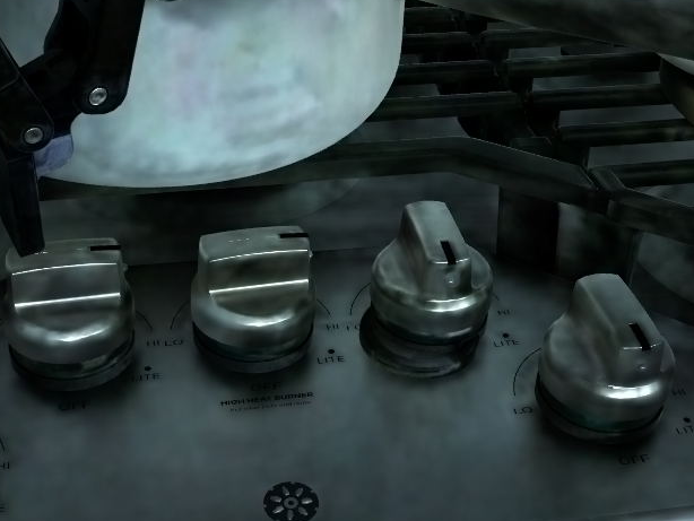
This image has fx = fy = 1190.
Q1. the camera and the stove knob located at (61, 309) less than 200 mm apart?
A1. No.

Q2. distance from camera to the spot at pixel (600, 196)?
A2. About 445 mm.

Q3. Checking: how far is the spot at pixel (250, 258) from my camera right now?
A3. About 390 mm.

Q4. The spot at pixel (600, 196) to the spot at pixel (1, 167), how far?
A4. About 225 mm.

